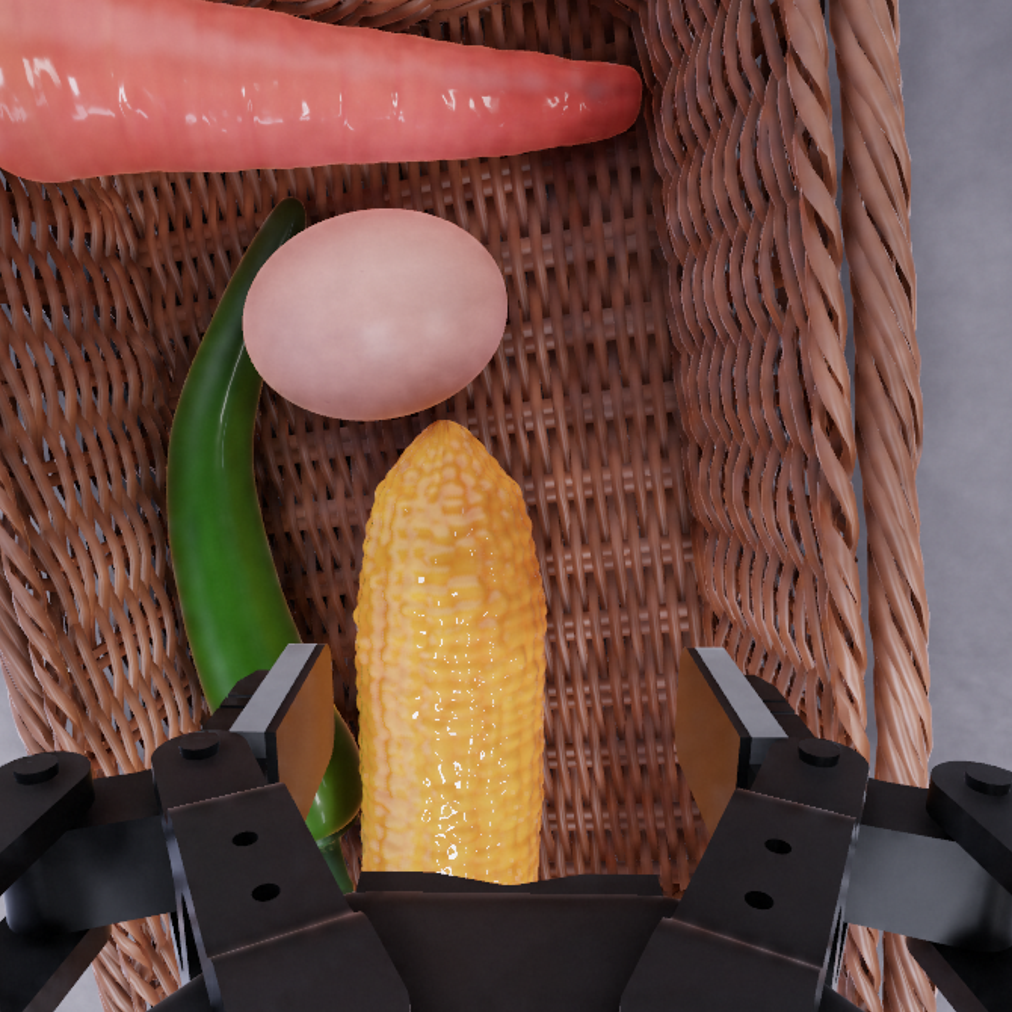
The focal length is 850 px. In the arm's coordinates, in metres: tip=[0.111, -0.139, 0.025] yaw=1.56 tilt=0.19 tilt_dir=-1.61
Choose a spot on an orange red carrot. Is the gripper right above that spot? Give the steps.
Orange red carrot: at (85, 74)
Where the gripper would land: (530, 638)
Gap right in the picture ≈ -0.079 m
Gap up in the picture ≈ 0.109 m
Picture right, in the arm's axes = (cos(yaw), sin(yaw)) = (cos(1.56), sin(1.56)) = (0.011, 1.000)
Picture up, in the arm's axes = (-sin(yaw), cos(yaw)) = (-1.000, 0.011)
Move = gap right × picture right + gap up × picture up = -0.079 × (0.011, 1.000) + 0.109 × (-1.000, 0.011) = (-0.110, -0.078) m
Target = tip + move = (0.111, -0.139) + (-0.110, -0.078) = (0.001, -0.217) m
Distance to move = √((-0.110)² + (-0.078)²) = 0.135 m
Lined up (within 0.02 m)? 0.135 ≥ 0.02, so no
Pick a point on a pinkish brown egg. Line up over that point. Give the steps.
Pinkish brown egg: at (349, 278)
Where the gripper would land: (530, 638)
Gap right in the picture ≈ -0.035 m
Gap up in the picture ≈ 0.074 m
Picture right, in the arm's axes = (cos(yaw), sin(yaw)) = (cos(1.56), sin(1.56)) = (0.011, 1.000)
Picture up, in the arm's axes = (-sin(yaw), cos(yaw)) = (-1.000, 0.011)
Move = gap right × picture right + gap up × picture up = -0.035 × (0.011, 1.000) + 0.074 × (-1.000, 0.011) = (-0.074, -0.034) m
Target = tip + move = (0.111, -0.139) + (-0.074, -0.034) = (0.037, -0.173) m
Distance to move = √((-0.074)² + (-0.034)²) = 0.081 m
Lined up before moving (within 0.02 m)? 0.081 ≥ 0.02, so no
